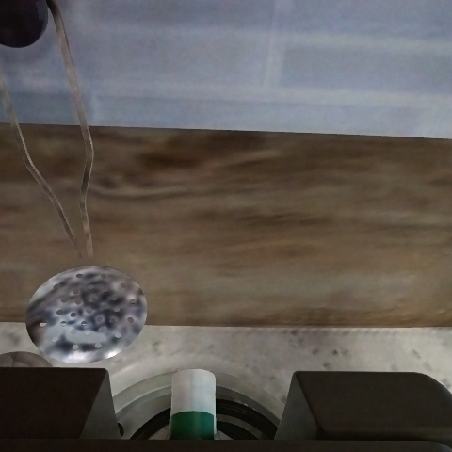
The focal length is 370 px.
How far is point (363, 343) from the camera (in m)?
0.235
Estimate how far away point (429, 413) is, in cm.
4.3
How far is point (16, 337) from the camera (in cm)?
22.6
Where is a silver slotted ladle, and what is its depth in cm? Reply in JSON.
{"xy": [83, 355], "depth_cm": 16.8}
